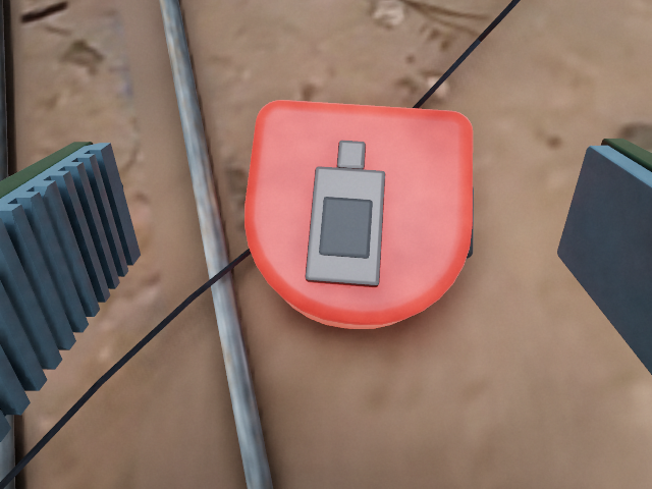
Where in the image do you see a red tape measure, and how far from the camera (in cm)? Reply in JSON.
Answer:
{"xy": [359, 226], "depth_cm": 12.0}

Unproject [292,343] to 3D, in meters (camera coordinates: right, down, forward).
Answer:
(-0.011, 0.034, 0.153)

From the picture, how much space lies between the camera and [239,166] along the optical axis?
170mm

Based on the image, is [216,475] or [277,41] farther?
[277,41]

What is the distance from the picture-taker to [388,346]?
0.152m

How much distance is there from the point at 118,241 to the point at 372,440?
0.104m

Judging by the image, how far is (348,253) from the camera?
0.119 m

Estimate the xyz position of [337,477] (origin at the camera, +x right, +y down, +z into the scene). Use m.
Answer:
(0.004, 0.075, 0.142)

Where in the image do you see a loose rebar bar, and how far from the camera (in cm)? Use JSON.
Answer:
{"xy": [184, 90], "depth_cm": 17.0}

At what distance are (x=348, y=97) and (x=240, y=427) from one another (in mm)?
124

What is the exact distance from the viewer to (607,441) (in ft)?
0.456

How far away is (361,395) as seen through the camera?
0.148 m

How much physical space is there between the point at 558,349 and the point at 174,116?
16.5 centimetres

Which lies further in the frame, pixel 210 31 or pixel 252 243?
pixel 210 31

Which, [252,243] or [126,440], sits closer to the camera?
[252,243]

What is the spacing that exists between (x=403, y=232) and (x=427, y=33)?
0.097 m

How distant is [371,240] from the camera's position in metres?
0.120

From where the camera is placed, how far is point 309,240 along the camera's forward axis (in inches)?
4.74

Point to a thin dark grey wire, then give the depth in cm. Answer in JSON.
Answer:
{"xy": [86, 397], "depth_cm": 12.8}

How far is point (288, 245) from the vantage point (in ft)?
0.404
